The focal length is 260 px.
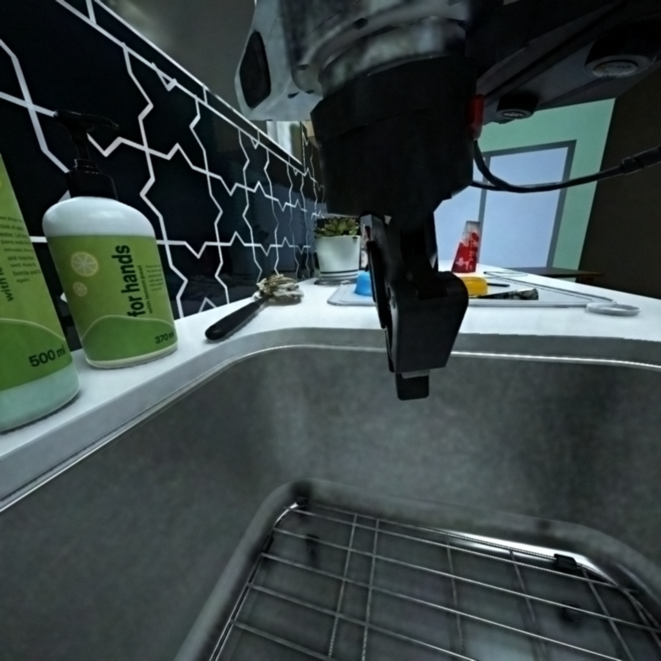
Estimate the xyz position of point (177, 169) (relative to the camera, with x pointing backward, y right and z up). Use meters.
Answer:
(-0.363, -0.212, 0.224)

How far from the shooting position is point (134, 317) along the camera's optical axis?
8.02 inches

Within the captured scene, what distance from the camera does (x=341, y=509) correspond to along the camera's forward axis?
12.66 inches

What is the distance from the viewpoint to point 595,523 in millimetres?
263

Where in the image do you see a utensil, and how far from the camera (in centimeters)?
(508, 295), 38.4 centimeters

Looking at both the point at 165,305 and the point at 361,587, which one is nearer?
the point at 165,305

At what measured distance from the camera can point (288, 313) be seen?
377mm

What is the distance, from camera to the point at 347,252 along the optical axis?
65.2 cm

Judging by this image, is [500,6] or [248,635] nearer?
[500,6]

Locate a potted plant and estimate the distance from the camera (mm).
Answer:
(332,265), 662 mm

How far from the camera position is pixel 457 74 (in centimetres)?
9.6

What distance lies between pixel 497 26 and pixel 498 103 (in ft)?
0.23

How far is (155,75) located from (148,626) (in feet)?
1.80

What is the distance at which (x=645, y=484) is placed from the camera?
0.23 metres

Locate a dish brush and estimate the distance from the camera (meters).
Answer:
[225,325], 0.270 meters

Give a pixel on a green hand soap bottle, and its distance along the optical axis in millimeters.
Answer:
(128, 305), 200 millimeters

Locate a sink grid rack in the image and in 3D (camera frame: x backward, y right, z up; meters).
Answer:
(570, 614), at (-0.222, 0.204, -0.241)

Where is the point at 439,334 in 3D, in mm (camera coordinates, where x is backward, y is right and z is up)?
(-114, 48, -2)

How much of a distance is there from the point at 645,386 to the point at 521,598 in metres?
0.22

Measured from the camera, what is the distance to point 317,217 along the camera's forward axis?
928mm

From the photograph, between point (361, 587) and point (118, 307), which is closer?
point (118, 307)

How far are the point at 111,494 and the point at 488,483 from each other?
0.34m
